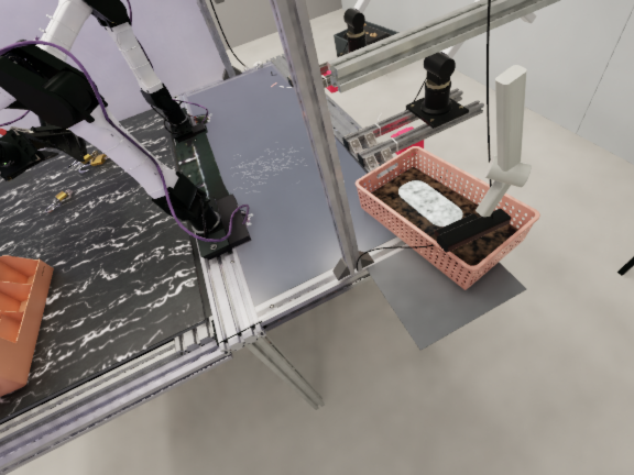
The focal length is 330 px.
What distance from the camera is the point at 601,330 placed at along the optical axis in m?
1.18

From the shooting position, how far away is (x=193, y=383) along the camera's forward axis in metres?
1.45

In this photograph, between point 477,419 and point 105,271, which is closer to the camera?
point 105,271

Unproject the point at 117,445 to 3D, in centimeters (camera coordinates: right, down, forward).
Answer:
(-78.2, 82.5, 136.0)

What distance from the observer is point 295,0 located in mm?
326

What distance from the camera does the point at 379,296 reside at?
1489 mm

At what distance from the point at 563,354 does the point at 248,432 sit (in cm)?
122.9

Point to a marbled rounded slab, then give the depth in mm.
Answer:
[433,208], 689 mm

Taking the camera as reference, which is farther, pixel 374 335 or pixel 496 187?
pixel 374 335

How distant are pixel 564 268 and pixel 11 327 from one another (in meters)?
1.86

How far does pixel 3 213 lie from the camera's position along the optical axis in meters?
1.16

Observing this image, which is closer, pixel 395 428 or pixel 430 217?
pixel 430 217

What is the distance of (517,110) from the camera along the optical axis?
382 millimetres

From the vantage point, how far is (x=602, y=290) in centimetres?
126.4

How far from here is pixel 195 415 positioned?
1.36 m

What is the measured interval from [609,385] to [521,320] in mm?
333

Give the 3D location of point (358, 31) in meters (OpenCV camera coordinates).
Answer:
(0.156, -0.758, 1.191)

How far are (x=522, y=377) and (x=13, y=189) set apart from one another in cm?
195.3
